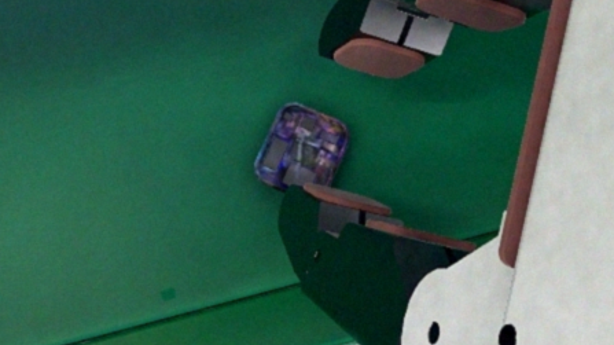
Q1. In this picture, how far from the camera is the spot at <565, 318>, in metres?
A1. 0.115

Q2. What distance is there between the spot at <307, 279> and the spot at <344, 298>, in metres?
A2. 0.034

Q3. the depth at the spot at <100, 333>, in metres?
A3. 0.329

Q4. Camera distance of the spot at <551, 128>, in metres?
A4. 0.129

